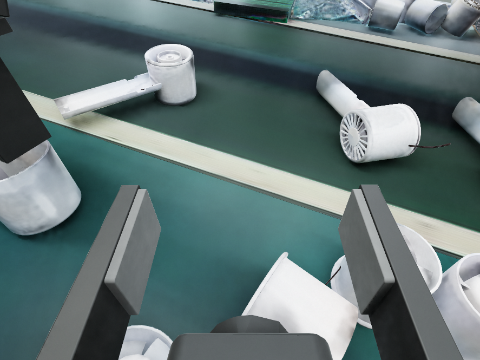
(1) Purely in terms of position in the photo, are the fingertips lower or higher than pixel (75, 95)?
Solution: Lower
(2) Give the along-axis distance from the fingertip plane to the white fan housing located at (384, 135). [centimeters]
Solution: 14.7 cm
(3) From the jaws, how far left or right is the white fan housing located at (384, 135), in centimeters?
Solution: Right: 12.9 cm
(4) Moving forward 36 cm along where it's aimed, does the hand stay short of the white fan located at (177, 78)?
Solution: No
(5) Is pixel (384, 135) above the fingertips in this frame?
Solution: Yes
